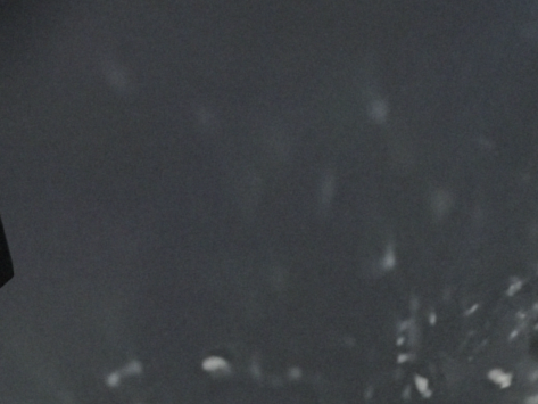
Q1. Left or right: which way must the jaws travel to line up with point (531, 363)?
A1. right

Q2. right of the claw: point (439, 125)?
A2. Yes

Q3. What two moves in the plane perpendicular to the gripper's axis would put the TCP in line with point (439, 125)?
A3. 0.048 metres to the right / 0.047 metres down

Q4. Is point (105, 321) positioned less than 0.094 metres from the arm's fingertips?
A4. No

